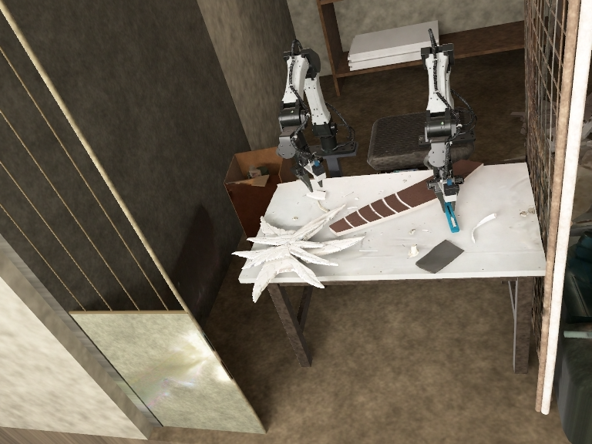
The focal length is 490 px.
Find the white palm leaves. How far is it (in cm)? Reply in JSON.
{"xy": [287, 250], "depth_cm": 147.0}
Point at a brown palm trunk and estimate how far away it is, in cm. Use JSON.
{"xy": [425, 196], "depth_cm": 154.7}
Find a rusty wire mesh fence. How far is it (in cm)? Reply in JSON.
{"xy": [534, 75], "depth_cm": 127.2}
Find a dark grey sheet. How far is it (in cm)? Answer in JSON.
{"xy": [449, 250], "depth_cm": 136.1}
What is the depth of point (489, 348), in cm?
170.6
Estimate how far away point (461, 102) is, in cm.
301.6
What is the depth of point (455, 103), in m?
3.02
